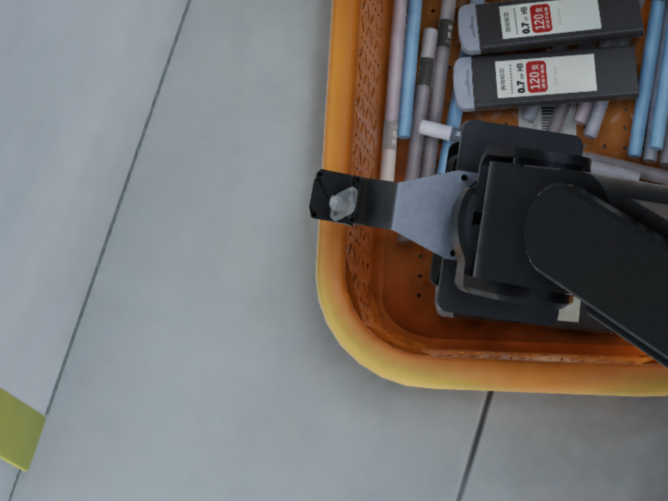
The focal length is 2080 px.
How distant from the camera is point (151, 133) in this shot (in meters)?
1.287

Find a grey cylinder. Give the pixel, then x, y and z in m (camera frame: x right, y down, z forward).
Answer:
(410,165), at (0.046, -0.052, 1.253)

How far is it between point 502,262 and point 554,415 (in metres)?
0.257

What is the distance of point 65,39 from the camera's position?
3.565ft

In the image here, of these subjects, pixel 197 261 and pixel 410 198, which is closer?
pixel 410 198

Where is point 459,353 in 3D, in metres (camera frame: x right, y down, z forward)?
(0.072, 0.059, 1.196)

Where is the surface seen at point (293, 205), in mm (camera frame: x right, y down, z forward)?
(-25, -28, 1268)

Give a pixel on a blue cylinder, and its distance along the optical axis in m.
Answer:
(404,110), 1.261 m

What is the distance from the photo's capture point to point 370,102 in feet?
4.059

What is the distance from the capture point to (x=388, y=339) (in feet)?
3.813

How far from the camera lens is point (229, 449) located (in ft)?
4.059

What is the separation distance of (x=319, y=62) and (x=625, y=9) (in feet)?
0.626

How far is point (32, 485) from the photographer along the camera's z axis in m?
1.244

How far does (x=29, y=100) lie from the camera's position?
1.059 metres

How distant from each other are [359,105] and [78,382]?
239 millimetres

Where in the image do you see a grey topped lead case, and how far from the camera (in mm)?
(529, 30), 1251 mm

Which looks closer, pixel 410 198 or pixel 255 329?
pixel 410 198

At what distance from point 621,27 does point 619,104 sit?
0.047 m

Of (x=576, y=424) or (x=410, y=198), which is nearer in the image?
(x=410, y=198)

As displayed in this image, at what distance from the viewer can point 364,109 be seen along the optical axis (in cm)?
121.9
